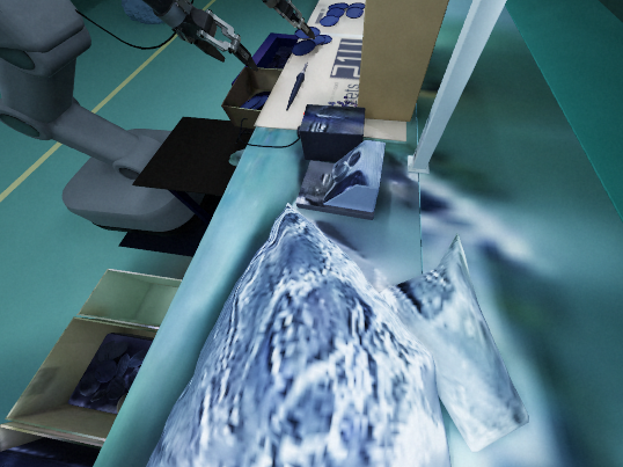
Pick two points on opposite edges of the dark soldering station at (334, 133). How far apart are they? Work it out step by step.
True size ≈ 12.9 cm
Edge pixels: (296, 131), (363, 135)
Size in the image = √((363 - 296)² + (135 - 131)²) = 67 px
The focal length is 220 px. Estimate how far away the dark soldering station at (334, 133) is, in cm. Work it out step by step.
Depth = focal length · true size / size in the image = 220 · 12.9 / 67 = 42.4 cm
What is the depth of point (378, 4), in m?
0.365
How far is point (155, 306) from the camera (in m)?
1.038
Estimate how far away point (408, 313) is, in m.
0.326
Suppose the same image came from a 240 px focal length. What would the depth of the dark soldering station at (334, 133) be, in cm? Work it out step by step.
Depth = focal length · true size / size in the image = 240 · 12.9 / 67 = 46.2 cm
